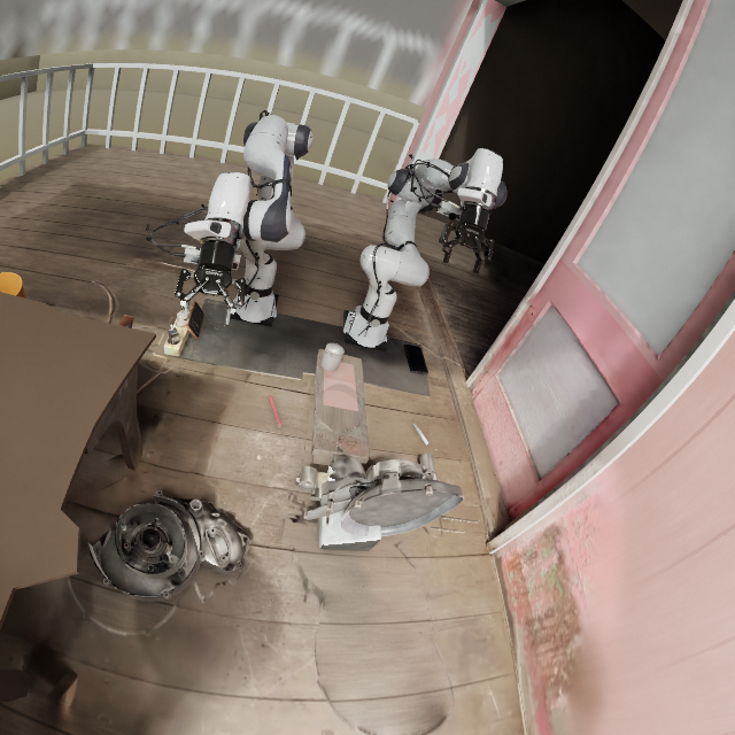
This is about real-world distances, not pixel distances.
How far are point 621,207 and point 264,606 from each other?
1402 mm

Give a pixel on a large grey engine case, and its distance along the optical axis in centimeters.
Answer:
[414,487], 67.9 centimeters

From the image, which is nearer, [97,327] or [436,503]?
[97,327]

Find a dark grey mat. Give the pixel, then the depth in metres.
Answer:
[303, 341], 1.371 metres

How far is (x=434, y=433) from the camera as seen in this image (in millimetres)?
1260

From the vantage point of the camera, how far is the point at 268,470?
0.950 m

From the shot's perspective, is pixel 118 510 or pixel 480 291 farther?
pixel 480 291

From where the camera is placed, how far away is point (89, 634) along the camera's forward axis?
0.475m

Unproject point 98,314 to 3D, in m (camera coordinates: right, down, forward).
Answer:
(-0.985, -0.195, 1.105)

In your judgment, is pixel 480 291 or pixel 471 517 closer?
pixel 471 517

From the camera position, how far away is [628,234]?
81.3 centimetres

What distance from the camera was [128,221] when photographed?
161.1cm

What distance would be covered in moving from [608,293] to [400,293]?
1170 mm

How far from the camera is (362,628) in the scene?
71.5 cm

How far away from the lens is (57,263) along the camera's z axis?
1.202 m

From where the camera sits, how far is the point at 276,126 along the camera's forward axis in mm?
836

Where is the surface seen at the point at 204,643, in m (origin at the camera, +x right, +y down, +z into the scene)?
(-0.340, 0.577, 0.576)

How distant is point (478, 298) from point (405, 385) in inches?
44.45

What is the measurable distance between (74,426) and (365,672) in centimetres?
75.8
